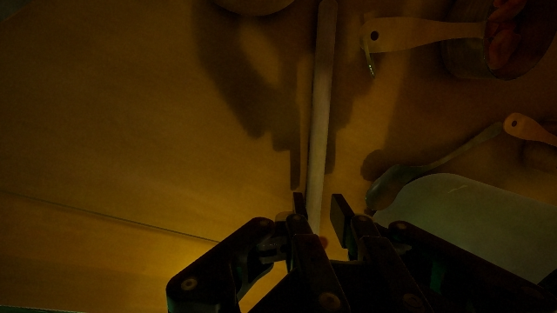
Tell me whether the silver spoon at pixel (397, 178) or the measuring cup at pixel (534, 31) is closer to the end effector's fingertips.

The silver spoon.

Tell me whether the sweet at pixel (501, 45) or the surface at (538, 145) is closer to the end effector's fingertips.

The sweet at pixel (501, 45).

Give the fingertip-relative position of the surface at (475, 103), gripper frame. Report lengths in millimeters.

Right: 152 mm, up: 73 mm, forward: 58 mm.

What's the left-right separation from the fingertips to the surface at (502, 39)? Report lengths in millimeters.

Right: 140 mm.

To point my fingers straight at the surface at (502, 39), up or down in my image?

Up.

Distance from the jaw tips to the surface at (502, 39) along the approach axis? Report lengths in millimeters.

31 mm.

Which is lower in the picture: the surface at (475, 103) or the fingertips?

The fingertips.

